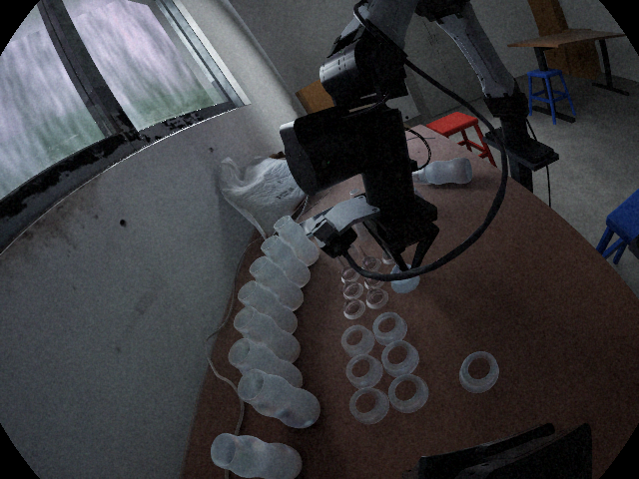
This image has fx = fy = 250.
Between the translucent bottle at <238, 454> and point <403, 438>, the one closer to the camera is the translucent bottle at <238, 454>.
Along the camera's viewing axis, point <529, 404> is 0.146m out.
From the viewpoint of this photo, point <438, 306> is 0.295m away.
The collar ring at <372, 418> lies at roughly 0.218m from the camera.
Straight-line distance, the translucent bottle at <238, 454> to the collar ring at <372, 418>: 0.141m.
